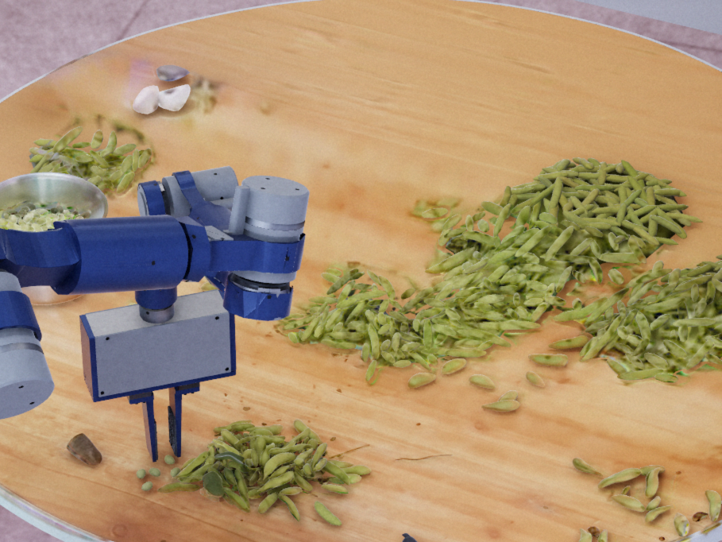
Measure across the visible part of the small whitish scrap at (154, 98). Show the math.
True size ≈ 6.9 cm
Edge pixels: (133, 101), (188, 95)
Size in pixels = √((188 - 133)² + (101 - 95)²) = 55 px
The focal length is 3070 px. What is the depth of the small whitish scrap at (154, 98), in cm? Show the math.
Depth = focal length × true size / size in pixels = 3070 × 6.9 / 55 = 385.1 cm
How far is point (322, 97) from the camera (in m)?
3.825
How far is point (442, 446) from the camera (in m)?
3.280
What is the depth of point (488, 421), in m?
3.312
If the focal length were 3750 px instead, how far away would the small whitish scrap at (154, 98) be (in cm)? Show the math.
Depth = focal length × true size / size in pixels = 3750 × 6.9 / 55 = 470.5 cm
